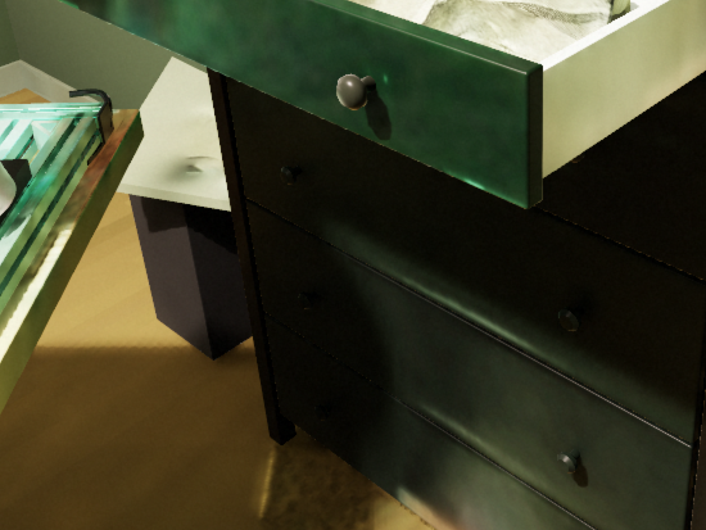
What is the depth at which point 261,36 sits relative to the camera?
2.772 feet

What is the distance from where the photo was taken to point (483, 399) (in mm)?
1358

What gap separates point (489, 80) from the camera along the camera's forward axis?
2.192 feet

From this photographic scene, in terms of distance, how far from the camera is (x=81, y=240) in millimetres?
1087

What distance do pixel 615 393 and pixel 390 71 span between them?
1.863ft

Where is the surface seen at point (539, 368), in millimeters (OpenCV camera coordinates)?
(222, 121, 1239)

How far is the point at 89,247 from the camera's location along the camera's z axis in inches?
97.26

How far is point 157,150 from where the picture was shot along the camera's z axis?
1.89m

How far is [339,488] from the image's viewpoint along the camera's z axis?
1809 mm

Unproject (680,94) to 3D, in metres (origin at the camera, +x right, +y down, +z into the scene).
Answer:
(0.293, -0.152, 0.896)

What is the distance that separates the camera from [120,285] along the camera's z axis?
2.34 m

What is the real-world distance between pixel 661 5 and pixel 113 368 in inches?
62.40

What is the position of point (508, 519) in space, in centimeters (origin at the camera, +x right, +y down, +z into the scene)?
(21.4, 34.0, 144.6)

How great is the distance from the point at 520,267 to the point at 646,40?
1.514 feet

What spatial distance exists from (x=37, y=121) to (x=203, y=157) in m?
0.67

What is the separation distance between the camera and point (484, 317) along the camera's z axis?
1.27 metres
